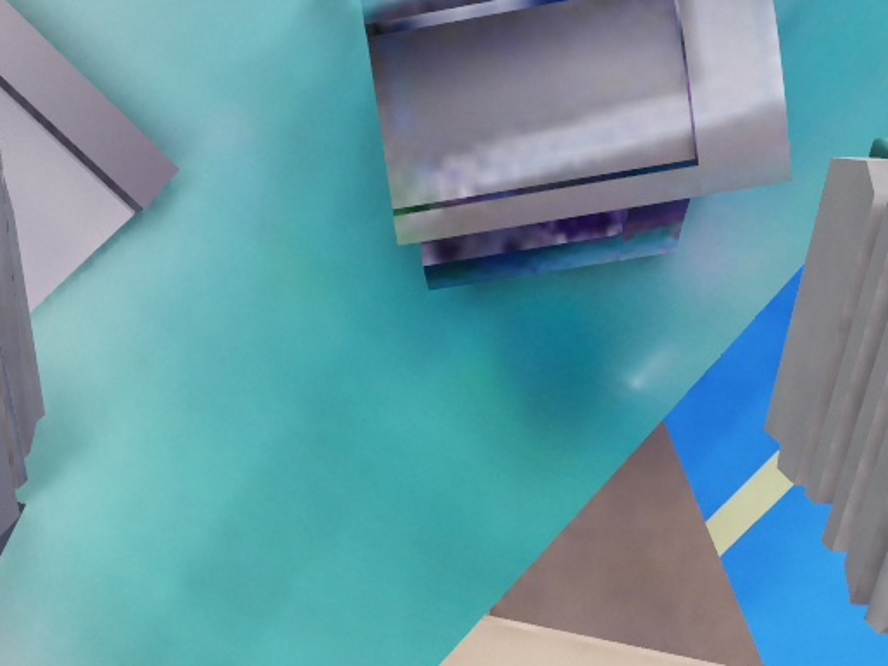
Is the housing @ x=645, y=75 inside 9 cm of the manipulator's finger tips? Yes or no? Yes.
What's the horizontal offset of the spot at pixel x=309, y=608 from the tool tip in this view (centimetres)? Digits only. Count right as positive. -2.0
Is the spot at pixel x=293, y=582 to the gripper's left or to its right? left
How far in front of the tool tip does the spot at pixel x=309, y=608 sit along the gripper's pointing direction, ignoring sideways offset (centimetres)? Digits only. 8.9
